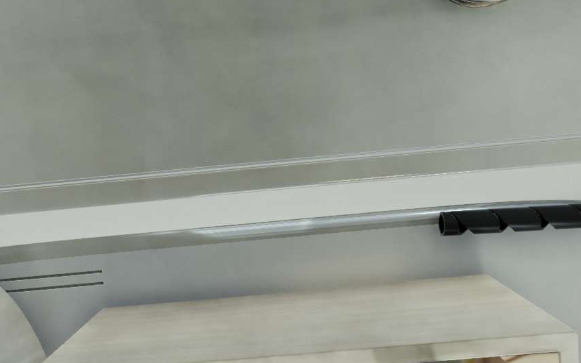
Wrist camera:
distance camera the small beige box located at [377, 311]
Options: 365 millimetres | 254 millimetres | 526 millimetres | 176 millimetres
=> 176 millimetres
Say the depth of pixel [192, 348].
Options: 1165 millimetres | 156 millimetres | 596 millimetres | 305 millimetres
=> 156 millimetres
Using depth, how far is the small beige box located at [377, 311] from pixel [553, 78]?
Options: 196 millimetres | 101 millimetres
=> 101 millimetres
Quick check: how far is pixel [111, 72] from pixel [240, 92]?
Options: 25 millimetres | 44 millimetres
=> 44 millimetres
